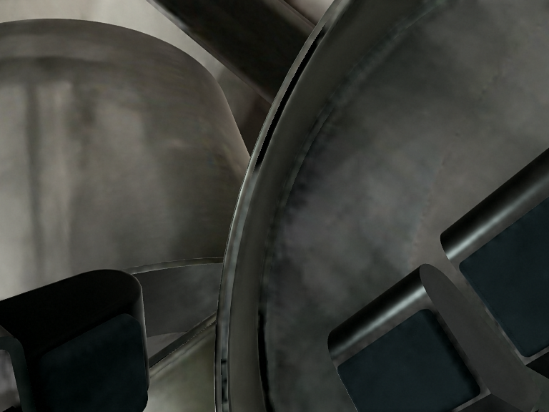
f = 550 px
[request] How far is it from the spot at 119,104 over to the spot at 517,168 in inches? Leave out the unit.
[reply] 6.1
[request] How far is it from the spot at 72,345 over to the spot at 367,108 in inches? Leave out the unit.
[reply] 4.4
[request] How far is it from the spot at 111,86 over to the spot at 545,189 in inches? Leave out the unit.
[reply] 7.5
